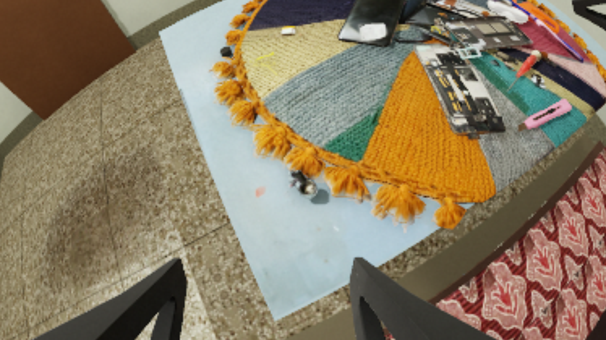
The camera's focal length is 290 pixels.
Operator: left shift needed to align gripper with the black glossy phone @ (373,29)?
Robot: nope
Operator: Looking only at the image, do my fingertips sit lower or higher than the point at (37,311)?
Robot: higher
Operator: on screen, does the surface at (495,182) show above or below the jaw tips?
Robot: above
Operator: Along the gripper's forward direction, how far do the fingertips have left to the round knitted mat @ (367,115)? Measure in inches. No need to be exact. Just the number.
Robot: 8
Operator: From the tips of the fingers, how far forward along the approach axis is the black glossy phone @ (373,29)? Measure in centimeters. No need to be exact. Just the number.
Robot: 31
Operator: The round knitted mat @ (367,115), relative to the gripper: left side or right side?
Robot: right
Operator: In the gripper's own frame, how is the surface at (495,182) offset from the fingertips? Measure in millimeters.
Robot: right by 211, then down by 16, then forward by 122
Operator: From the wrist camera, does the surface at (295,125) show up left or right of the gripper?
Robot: right
